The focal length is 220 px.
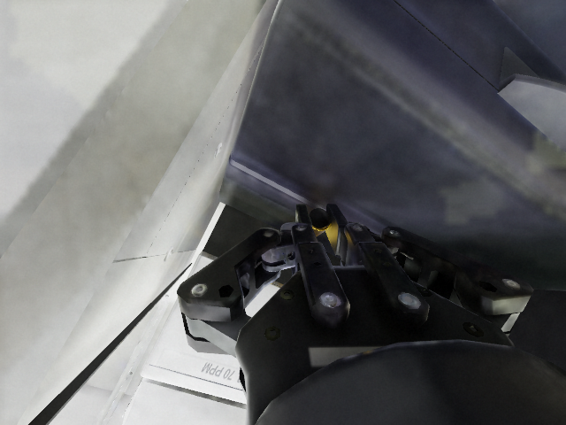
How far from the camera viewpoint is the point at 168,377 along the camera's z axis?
0.150 metres

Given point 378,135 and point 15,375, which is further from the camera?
point 378,135

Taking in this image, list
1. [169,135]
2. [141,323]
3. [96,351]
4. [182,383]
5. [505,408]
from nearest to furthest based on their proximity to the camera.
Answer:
[505,408]
[169,135]
[96,351]
[182,383]
[141,323]

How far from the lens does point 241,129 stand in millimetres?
145

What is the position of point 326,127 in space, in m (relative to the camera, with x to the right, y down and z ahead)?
(0.023, -0.045, 0.118)

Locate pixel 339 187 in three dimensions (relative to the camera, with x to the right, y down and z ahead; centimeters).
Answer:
(4.1, -1.9, 16.5)

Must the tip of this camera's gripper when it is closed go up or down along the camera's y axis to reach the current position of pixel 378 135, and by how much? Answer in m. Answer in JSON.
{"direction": "up", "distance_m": 0.041}

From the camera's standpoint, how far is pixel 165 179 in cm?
7.9

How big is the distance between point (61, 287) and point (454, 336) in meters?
0.099

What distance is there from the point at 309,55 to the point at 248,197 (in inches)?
7.00

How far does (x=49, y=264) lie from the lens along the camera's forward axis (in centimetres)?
3.7

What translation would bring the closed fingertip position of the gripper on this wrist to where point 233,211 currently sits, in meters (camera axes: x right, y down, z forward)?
(-0.096, -0.004, 0.158)

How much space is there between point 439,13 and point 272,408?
16.1cm

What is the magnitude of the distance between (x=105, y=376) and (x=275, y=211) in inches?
30.13

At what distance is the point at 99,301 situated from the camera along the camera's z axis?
2.78 inches

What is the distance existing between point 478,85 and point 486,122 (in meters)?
0.019

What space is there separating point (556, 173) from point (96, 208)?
0.637 ft

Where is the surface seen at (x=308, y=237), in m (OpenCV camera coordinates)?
(0.013, 0.013, 0.113)

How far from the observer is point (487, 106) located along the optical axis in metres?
0.105

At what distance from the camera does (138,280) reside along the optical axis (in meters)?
0.109

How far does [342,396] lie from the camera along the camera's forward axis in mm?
34

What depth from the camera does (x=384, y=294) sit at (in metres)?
0.075

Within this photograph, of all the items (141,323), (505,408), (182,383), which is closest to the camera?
(505,408)

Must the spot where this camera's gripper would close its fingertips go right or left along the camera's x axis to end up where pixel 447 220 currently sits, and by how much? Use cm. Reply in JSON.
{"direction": "right", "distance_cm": 9.0}

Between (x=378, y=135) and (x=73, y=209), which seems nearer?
(x=73, y=209)

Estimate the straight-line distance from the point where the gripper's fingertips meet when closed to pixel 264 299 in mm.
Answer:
77

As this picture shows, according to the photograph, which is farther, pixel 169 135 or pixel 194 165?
pixel 194 165
